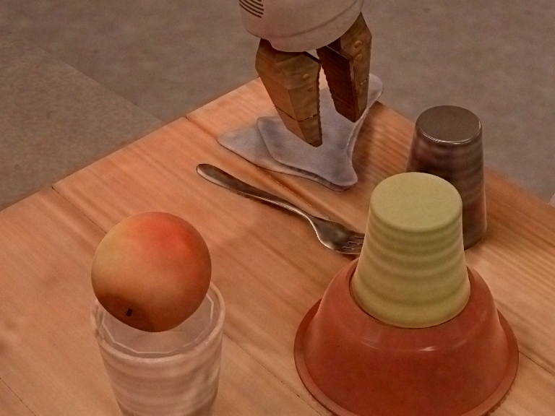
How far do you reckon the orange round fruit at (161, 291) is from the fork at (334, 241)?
29.4 cm
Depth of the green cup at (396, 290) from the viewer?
81.5 cm
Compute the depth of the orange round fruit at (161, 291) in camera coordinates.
72.3 cm
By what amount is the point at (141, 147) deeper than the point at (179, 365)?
33.8 cm
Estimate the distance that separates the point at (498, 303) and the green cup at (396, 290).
15.5 cm
